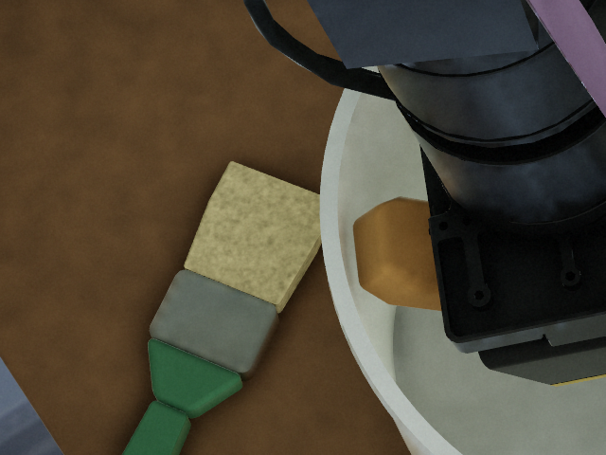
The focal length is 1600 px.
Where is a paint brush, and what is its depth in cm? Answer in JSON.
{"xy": [258, 281], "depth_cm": 57.0}
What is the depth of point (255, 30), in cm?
62.2
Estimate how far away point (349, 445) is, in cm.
55.6
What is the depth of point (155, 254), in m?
0.589
